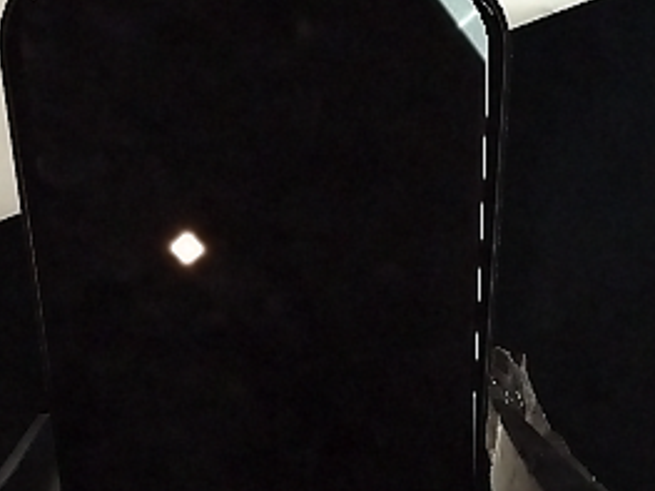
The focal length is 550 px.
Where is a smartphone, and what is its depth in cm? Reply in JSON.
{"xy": [327, 210], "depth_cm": 9.3}
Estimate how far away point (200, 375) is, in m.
0.099
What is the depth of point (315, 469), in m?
0.105
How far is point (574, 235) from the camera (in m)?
0.141
